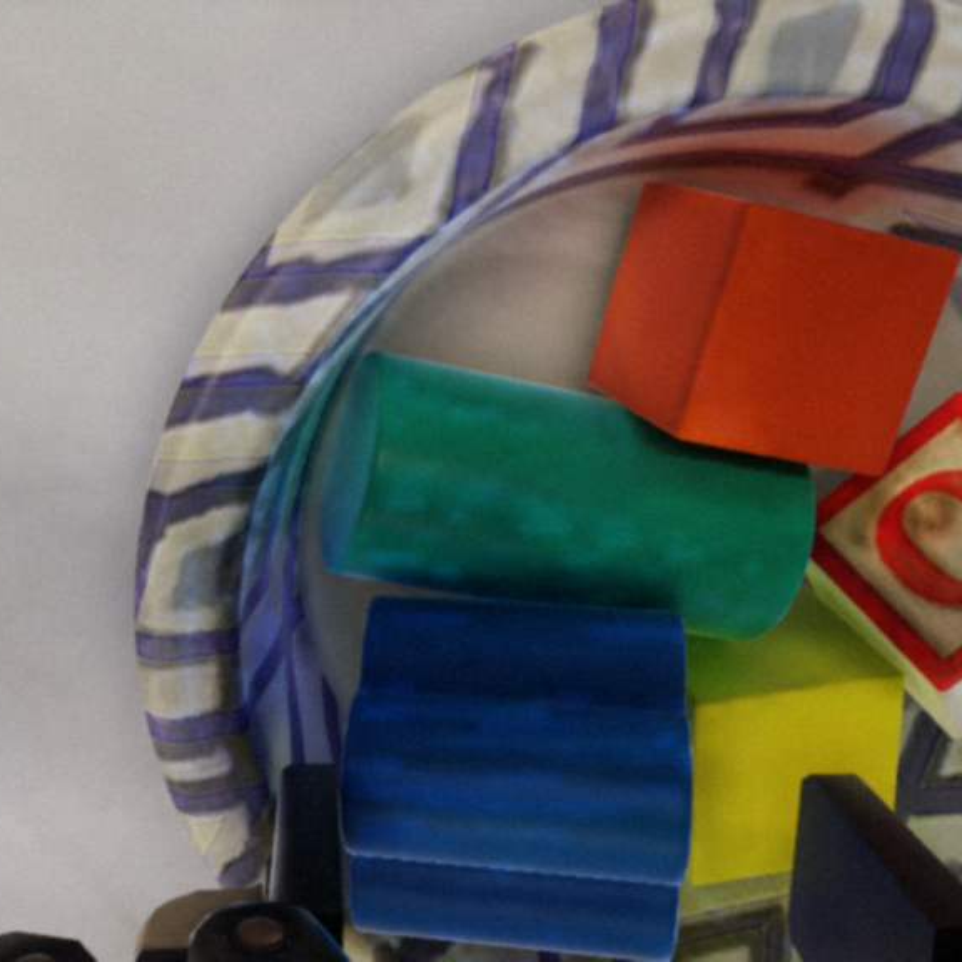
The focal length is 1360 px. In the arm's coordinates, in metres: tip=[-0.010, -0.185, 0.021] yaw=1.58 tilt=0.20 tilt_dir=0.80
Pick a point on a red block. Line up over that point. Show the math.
Red block: pixel (839, 333)
Going straight down, the gripper lands at: (490, 696)
Gap right in the image ≈ 0.035 m
Gap up in the image ≈ 0.058 m
Image right, in the arm's axes = (cos(yaw), sin(yaw)) = (cos(1.58), sin(1.58)) = (-0.009, 1.000)
Image up, in the arm's axes = (-sin(yaw), cos(yaw)) = (-1.000, -0.009)
Move = gap right * image right + gap up * image up = 0.035 * (-0.009, 1.000) + 0.058 * (-1.000, -0.009) = (-0.058, 0.034) m
Goal = tip + move = (-0.010, -0.185) + (-0.058, 0.034) = (-0.068, -0.151) m
Distance to move = sqrt((-0.058)^2 + 0.034^2) = 0.067 m
Lined up to begin with (within 0.02 m)? 0.067 >= 0.02, so no
